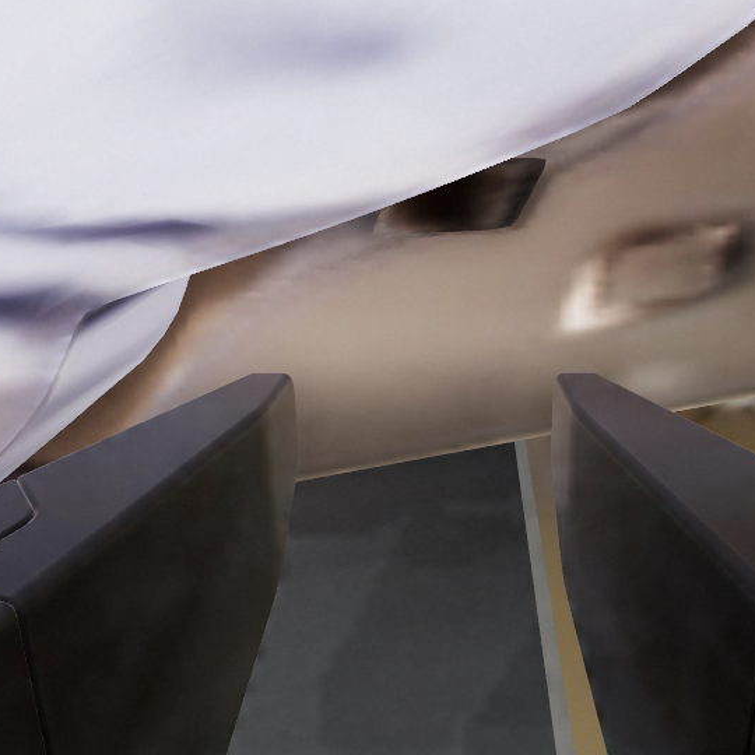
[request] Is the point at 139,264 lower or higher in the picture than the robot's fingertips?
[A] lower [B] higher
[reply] B
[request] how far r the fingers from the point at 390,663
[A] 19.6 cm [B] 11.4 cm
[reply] A
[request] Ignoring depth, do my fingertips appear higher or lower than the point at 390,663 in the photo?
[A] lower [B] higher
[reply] B
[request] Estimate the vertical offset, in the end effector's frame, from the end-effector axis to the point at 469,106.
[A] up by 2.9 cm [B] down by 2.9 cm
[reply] A
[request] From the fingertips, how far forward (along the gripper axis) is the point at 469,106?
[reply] 2.2 cm
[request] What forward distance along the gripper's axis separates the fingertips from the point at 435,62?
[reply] 1.8 cm
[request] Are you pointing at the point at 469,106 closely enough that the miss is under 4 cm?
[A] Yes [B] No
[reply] A
